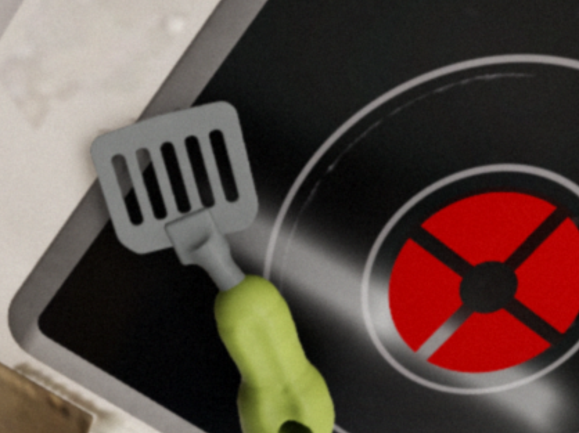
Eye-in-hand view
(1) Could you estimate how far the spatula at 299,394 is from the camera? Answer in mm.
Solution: 133 mm
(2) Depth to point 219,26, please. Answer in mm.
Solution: 123 mm
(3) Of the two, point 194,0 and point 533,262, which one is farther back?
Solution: Point 533,262
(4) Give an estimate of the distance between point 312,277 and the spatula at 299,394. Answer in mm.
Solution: 28 mm
